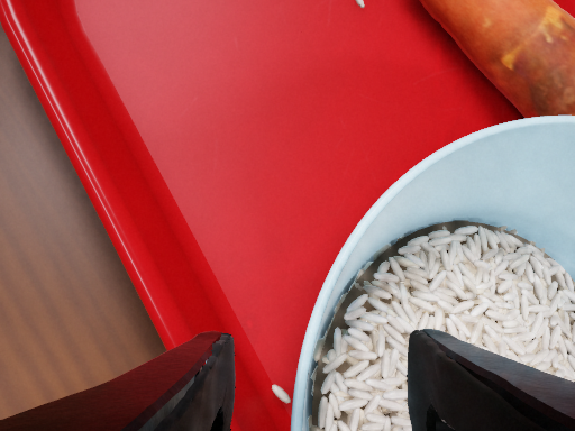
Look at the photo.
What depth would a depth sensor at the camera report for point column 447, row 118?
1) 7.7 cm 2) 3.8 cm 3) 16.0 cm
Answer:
3)
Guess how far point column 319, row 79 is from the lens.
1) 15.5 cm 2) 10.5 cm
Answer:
1)
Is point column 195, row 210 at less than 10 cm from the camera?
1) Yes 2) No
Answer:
2)
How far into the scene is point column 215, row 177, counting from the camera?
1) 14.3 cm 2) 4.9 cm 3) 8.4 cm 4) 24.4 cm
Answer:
1)
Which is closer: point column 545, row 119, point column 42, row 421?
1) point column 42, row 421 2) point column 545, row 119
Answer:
1)
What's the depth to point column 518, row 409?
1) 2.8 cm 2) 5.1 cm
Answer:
2)
